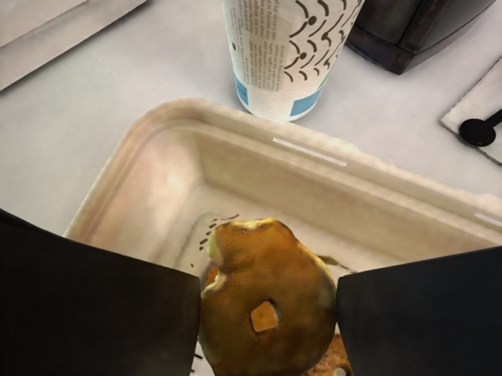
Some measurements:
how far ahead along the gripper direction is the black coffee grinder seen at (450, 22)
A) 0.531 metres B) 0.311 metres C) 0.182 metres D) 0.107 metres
C
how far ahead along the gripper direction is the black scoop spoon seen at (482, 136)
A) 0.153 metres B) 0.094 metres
A
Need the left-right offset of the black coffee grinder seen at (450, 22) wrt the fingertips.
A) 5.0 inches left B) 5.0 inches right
B
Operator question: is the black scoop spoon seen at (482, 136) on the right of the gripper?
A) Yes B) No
A
